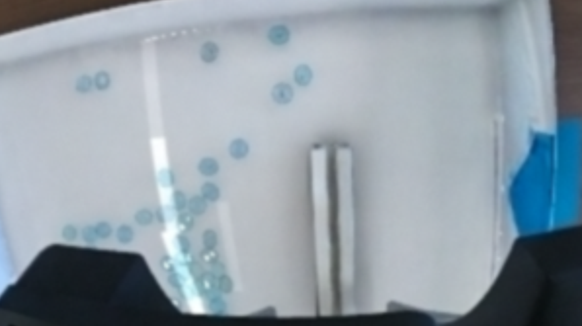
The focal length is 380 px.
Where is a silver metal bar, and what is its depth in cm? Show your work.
Location: (334, 166)
Edges: (314, 229), (353, 229)
Span in pixels = 353 - 314 = 39 px
Actual span ≈ 1.9 cm
Depth = focal length * actual span / span in pixels = 380 * 1.9 / 39 = 18.5 cm
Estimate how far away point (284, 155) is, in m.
0.204
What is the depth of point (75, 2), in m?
0.191
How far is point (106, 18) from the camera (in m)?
0.166
